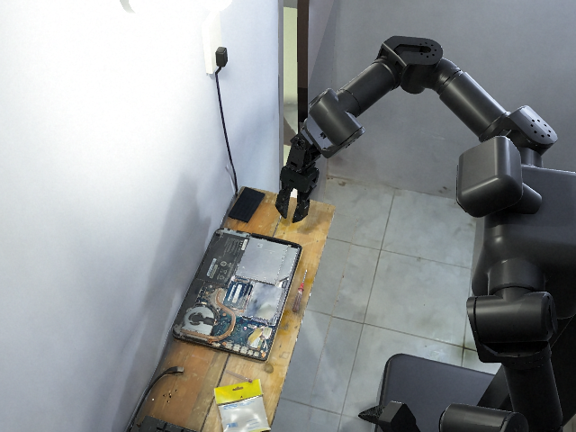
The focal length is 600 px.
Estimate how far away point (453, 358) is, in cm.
261.1
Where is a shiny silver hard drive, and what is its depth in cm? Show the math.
Position in the image: (265, 298)
Opposite edges: (249, 298), (278, 308)
Apparent span = sqrt((278 - 249)^2 + (308 - 298)^2) = 31 px
Physical span: about 7.3 cm
Depth = focal length * physical span / apparent span = 600 * 7.3 / 31 = 141.3 cm
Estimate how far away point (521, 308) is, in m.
1.053
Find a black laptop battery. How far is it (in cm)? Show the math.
Position in the image: (230, 252)
Opposite edges: (207, 252), (238, 265)
Apparent span = sqrt((238 - 207)^2 + (265 - 252)^2) = 34 px
Physical span: about 8.6 cm
Depth = focal length * physical span / apparent span = 600 * 8.6 / 34 = 151.8 cm
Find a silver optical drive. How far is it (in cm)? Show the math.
Position in the image: (262, 261)
Opposite edges: (244, 252), (291, 268)
Apparent span = sqrt((291 - 244)^2 + (268 - 252)^2) = 50 px
Physical span: about 12.8 cm
Depth = focal length * physical span / apparent span = 600 * 12.8 / 50 = 153.6 cm
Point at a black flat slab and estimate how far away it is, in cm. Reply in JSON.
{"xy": [244, 207], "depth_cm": 165.8}
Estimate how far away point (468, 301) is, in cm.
111.4
